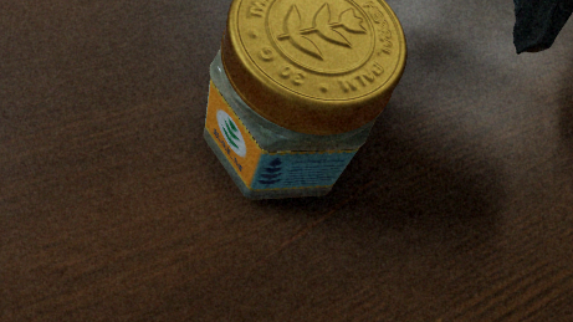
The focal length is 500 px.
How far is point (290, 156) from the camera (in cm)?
11.1
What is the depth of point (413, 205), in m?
0.146
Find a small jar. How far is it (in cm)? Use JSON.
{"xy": [317, 159], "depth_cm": 11.5}
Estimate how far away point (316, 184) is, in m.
0.129
